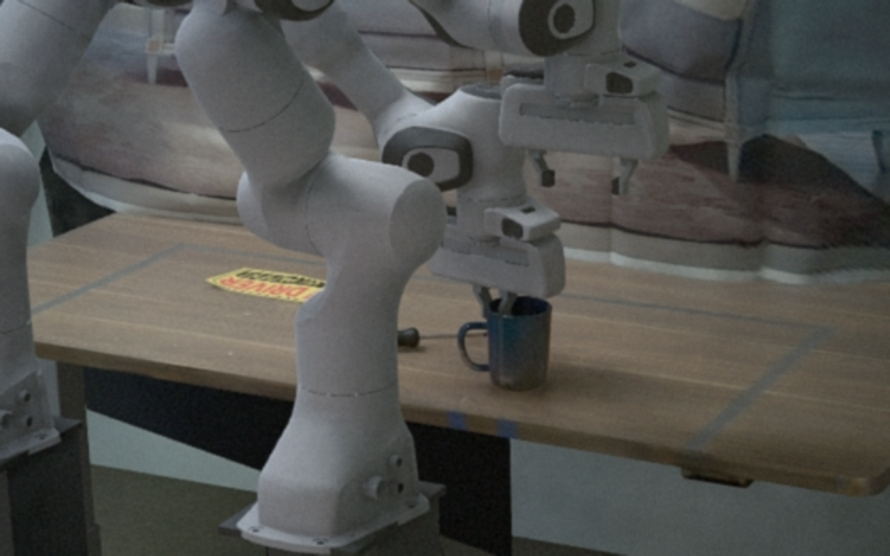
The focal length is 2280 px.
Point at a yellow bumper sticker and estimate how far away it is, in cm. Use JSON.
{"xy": [263, 284], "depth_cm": 330.4}
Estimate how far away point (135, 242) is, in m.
3.542
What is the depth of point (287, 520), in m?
2.413
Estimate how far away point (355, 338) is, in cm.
241.7
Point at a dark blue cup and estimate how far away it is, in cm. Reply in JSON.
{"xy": [512, 370], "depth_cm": 282.9}
